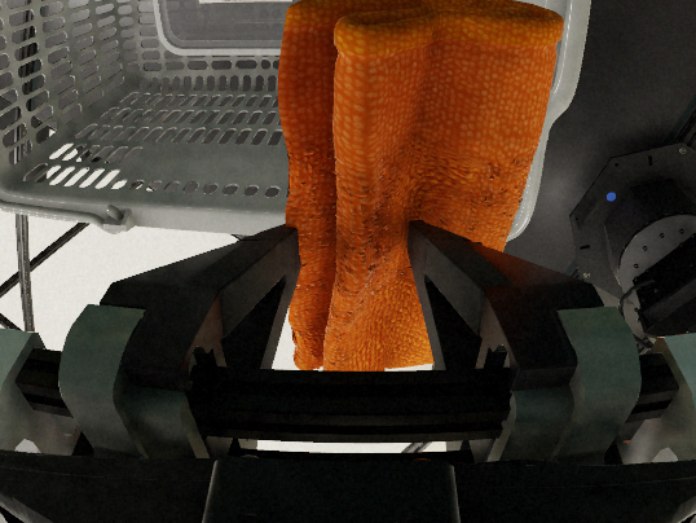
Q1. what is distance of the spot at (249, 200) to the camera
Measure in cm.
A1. Approximately 36.2 cm.

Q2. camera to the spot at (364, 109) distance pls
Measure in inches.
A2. About 4.6 in.

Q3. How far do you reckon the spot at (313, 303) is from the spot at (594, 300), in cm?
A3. 11.7 cm or so.

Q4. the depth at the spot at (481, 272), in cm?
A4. I'd say 10.5 cm.

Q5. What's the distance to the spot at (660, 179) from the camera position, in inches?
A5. Somewhere near 18.9 in.

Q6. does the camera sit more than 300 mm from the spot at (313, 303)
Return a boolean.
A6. False

